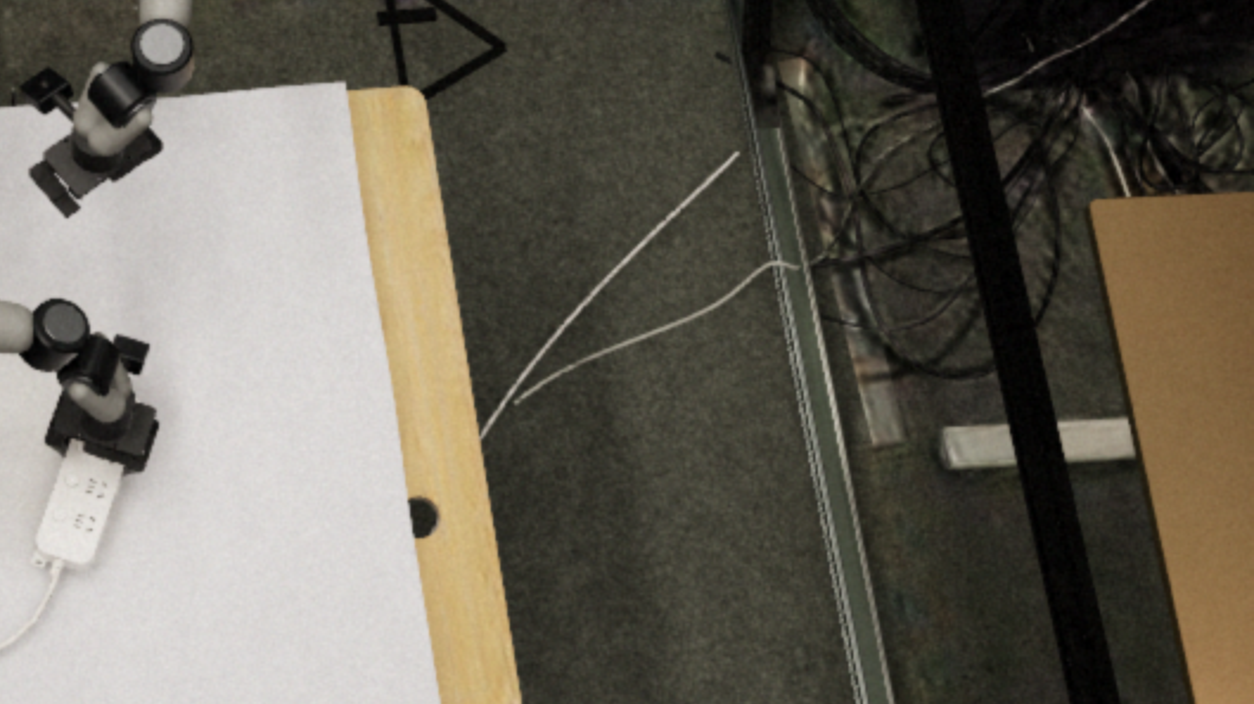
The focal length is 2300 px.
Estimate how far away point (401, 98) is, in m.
2.893
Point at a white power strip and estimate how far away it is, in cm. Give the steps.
Location: (79, 503)
Edge pixels: (50, 502), (108, 522)
Size in the image = √((108 − 50)² + (522 − 502)²) = 61 px
Actual size ≈ 7.0 cm
Distance from the camera = focal length × actual size / size in the image = 2300 × 7.0 / 61 = 263.9 cm
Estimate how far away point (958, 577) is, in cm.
350.3
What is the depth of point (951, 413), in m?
3.595
